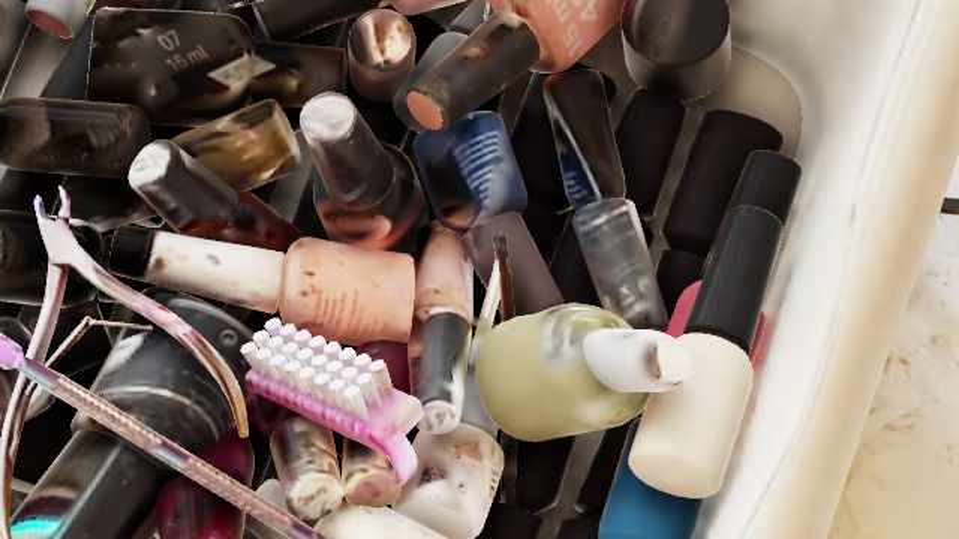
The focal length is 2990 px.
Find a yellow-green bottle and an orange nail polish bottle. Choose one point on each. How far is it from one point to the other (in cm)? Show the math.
Yellow-green bottle: pixel (541, 354), depth ≈ 74.1 cm
Orange nail polish bottle: pixel (315, 279), depth ≈ 76.9 cm
Gap in the image plane ≈ 6.1 cm
Depth gap = 76.9 − 74.1 = 2.8 cm
Distance = √(gap in the image plane² + depth gap²) = √(6.1² + 2.8²) = 6.7 cm
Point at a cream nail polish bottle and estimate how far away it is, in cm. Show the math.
Location: (690, 440)
Edges: (667, 492), (762, 209)
Span in pixels = √((762 − 667)² + (492 − 209)²) = 299 px
Actual span ≈ 7.8 cm
Depth = focal length × actual span ÷ span in pixels = 2990 × 7.8 ÷ 299 = 78.0 cm
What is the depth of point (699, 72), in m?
0.807
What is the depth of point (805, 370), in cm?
67.6
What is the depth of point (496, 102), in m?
0.822
